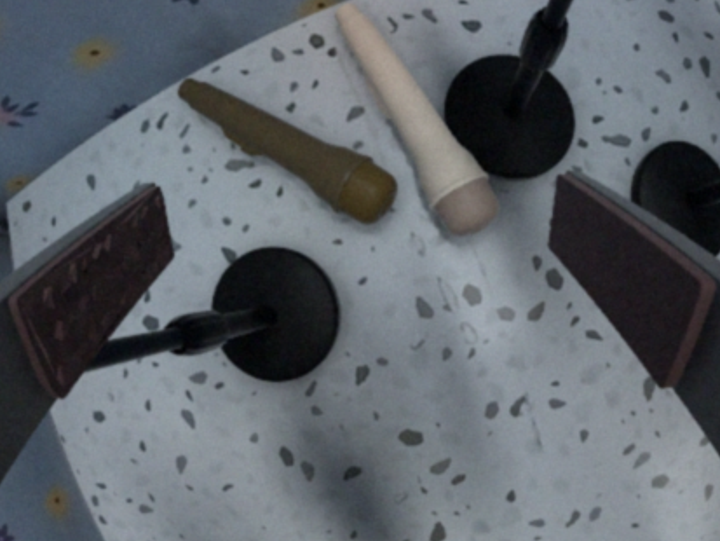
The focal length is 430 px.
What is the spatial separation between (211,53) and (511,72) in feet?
0.928

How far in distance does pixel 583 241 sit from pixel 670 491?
39.7cm

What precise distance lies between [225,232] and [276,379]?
0.136 metres

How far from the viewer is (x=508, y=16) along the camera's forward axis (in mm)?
336

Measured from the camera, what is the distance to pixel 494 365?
0.332 m

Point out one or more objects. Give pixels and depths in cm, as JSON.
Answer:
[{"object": "black stand", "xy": [290, 335], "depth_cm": 33.8}, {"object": "brown microphone", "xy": [340, 177], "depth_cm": 30.4}, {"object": "cream microphone", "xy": [452, 198], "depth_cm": 29.5}]

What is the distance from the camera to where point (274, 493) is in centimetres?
35.7

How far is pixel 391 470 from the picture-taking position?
0.341 m

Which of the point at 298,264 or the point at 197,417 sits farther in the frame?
the point at 197,417

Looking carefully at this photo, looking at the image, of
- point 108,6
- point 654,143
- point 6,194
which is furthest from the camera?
point 6,194

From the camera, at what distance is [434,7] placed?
1.138ft

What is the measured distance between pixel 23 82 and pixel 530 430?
21.22 inches

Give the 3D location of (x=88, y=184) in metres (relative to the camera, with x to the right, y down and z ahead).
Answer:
(-0.298, -0.091, 0.399)

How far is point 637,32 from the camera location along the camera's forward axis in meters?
0.315

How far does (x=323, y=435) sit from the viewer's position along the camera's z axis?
351 mm

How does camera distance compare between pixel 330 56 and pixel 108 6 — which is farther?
pixel 330 56

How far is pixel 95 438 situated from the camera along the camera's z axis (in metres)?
0.390

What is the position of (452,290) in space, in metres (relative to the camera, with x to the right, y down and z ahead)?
(0.074, 0.016, 0.339)
